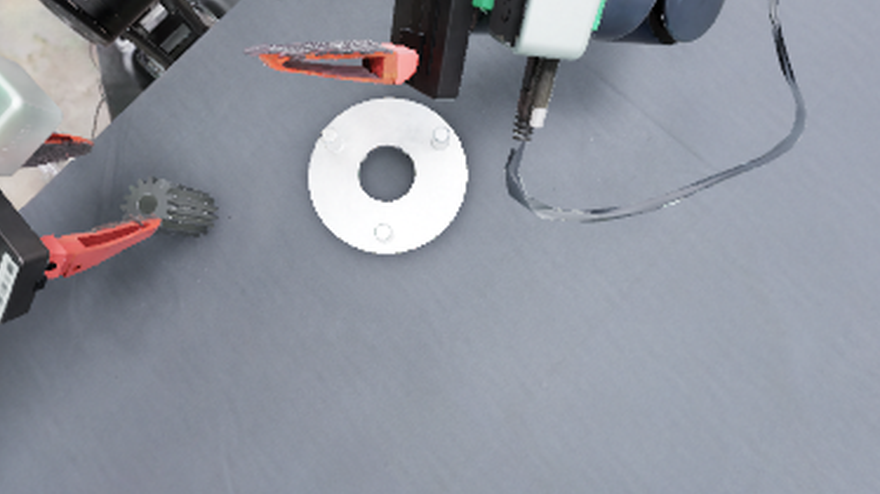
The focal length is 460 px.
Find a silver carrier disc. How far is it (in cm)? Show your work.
Location: (405, 224)
Edges: (308, 176), (465, 176)
Span in pixels = 465 - 308 = 157 px
Actual span ≈ 13.6 cm
Depth = focal length × actual span / span in pixels = 460 × 13.6 / 157 = 39.8 cm
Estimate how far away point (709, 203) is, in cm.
38.2
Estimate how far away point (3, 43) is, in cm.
152.0
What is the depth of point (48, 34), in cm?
151.1
